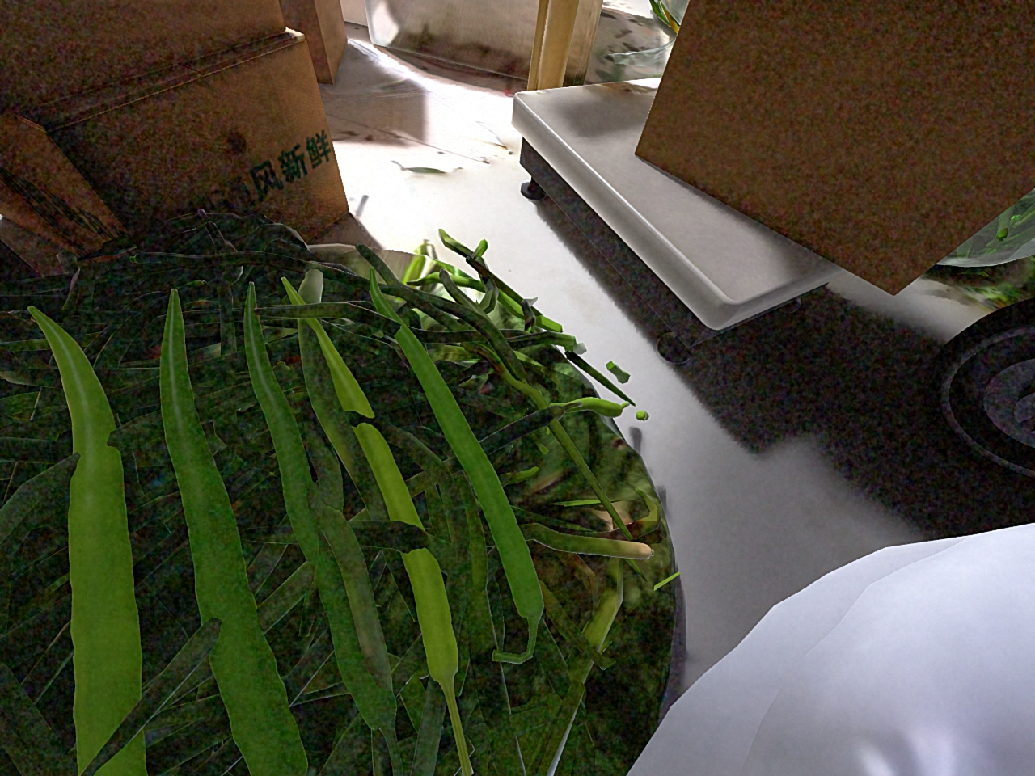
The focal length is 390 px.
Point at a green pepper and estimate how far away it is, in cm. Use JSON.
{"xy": [105, 630], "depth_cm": 11.7}
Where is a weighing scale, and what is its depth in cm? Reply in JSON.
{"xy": [746, 260], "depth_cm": 36.5}
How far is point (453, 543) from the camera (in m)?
0.170
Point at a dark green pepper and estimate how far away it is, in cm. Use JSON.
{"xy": [277, 733], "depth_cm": 11.8}
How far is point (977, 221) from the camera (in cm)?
30.2
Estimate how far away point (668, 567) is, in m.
0.278
